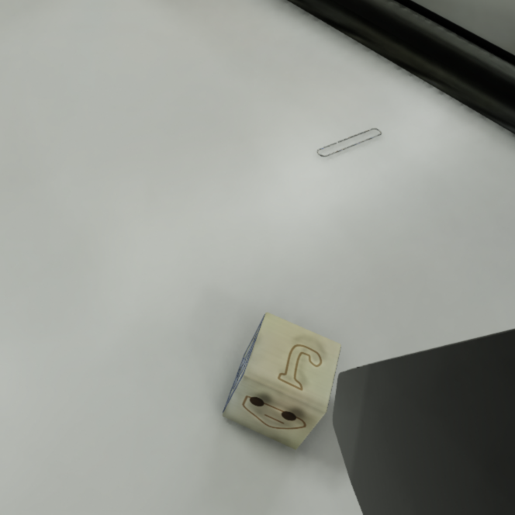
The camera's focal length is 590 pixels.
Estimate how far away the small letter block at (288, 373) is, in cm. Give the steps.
Actual size ≈ 4.0 cm
Edges: (262, 434), (308, 329)
Apparent size = sqrt((308 - 262)^2 + (434 - 329)^2) = 115 px
Depth = focal length * actual size / apparent size = 590 * 4.0 / 115 = 20.5 cm
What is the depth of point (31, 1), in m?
0.388
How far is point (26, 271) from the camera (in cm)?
23.9
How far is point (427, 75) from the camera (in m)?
0.420
